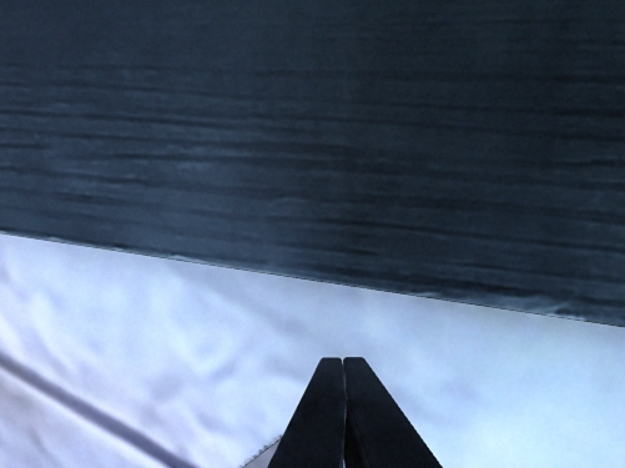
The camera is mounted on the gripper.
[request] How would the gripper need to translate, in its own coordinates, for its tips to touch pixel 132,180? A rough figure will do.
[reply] Should be 2 in to the left, 1 in up and 1 in forward.
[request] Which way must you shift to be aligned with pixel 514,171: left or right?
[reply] My answer: right.
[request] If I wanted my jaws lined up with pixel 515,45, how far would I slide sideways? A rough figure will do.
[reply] Probably 1 in to the right.
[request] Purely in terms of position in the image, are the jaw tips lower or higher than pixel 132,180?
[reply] In the image, the jaw tips appear lower than pixel 132,180.
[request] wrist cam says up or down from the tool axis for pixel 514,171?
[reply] Up, in the image.
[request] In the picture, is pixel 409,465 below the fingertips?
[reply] Yes.
